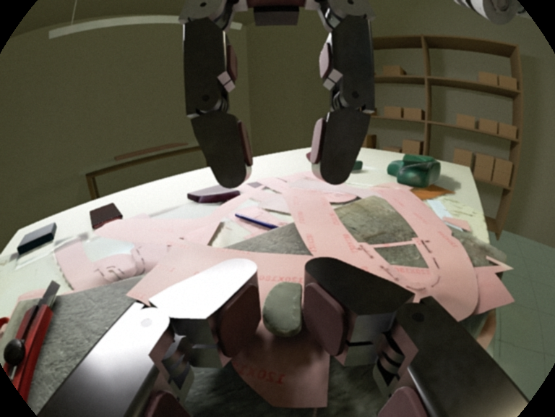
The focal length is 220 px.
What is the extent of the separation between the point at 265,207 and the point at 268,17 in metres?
0.315

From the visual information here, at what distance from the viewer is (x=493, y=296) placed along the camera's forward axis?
0.099 m

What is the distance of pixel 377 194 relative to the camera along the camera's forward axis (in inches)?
17.54

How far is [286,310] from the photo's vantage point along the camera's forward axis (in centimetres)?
11.1

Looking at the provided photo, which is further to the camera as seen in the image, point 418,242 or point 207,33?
point 418,242

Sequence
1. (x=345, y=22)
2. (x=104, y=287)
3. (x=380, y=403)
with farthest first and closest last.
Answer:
(x=104, y=287), (x=345, y=22), (x=380, y=403)

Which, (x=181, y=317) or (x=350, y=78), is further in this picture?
(x=350, y=78)

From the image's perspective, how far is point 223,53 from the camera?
0.114 m

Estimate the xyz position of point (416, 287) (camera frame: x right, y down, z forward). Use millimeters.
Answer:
(99, 56, 127)

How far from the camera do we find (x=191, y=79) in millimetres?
117

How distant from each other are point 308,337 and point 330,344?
30 mm

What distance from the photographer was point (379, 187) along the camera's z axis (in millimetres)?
502

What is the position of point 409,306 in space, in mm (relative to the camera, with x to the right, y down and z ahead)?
(48, 36, 65)

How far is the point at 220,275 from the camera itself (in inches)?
3.78

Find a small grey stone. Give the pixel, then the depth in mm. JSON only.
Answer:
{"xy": [283, 323], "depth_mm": 103}

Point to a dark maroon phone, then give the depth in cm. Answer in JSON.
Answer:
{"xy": [100, 216], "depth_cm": 39.1}

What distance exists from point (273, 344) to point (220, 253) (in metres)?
0.105

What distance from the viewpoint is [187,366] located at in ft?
0.229

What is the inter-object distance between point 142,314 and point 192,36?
0.164 metres

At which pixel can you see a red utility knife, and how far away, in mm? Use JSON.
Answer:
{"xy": [48, 304], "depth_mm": 97}

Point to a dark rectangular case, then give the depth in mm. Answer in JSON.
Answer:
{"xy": [42, 235], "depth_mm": 278}
